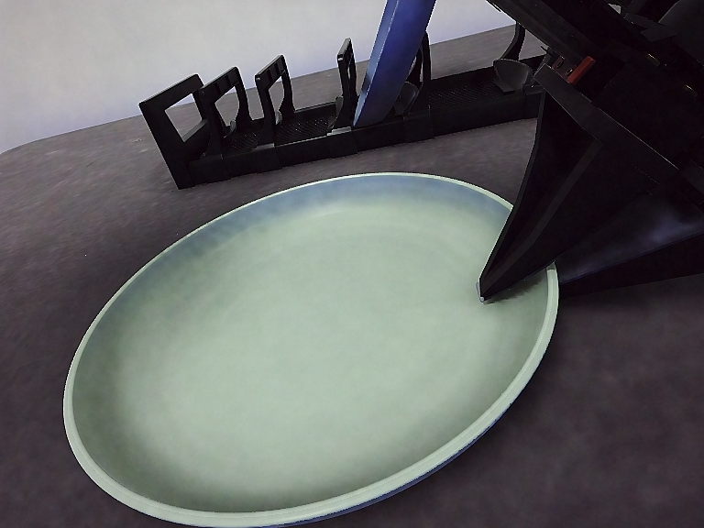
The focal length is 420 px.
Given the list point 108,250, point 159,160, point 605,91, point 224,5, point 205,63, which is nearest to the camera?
point 605,91

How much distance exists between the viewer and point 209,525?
10.1 centimetres

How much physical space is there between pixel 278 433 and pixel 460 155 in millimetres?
238

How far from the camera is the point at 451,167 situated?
0.293 m

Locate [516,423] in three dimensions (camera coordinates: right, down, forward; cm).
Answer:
(5.2, 5.1, 13.1)

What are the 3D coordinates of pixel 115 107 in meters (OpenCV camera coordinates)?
(-0.448, -0.295, 0.784)

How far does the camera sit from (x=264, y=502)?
0.401 feet

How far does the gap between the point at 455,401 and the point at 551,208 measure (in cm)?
7.0

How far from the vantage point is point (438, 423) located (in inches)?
5.23

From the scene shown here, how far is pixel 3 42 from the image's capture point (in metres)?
0.726

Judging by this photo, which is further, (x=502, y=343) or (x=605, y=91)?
(x=502, y=343)

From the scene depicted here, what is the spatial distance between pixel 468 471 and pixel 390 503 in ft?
0.082

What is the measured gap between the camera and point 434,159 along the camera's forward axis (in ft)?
1.022

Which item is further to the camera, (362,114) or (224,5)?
(224,5)

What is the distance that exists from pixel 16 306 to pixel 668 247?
350mm

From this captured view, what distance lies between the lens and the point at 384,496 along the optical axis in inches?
3.94

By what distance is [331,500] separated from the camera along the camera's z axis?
98 millimetres
